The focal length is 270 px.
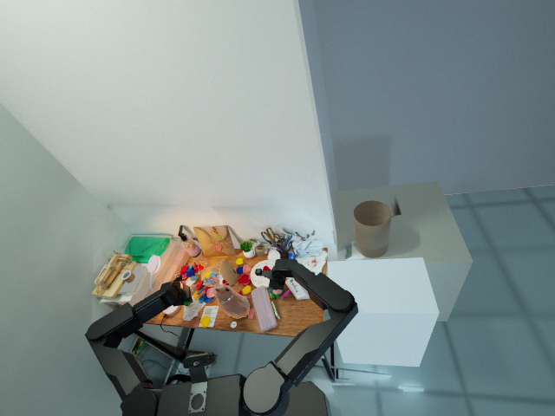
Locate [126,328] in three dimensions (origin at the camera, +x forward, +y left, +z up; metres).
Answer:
(1.067, 0.596, -0.476)

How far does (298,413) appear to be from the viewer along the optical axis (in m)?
1.382

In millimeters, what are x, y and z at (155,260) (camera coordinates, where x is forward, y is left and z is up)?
(1284, 577, -248)

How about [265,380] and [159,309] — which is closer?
[265,380]

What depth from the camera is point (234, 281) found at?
1.401 m

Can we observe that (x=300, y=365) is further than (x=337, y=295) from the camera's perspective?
No

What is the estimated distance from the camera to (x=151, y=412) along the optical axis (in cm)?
82.9

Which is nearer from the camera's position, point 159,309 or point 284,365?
point 284,365

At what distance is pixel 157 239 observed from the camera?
5.091ft

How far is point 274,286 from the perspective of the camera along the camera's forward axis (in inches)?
46.89

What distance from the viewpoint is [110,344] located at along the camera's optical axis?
104.3 centimetres

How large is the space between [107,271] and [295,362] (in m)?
1.047

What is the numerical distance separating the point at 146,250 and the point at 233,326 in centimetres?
65.1

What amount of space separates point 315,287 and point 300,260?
1.372ft

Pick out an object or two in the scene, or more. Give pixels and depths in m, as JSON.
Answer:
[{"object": "translucent plastic bag", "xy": [238, 310], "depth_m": 1.210}, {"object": "light wooden stand", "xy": [113, 282], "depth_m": 1.378}, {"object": "brown envelope", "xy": [218, 234], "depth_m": 1.466}]

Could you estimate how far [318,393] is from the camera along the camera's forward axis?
142.2 cm

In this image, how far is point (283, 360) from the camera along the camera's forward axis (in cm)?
85.2

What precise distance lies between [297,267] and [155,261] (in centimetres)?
68.5
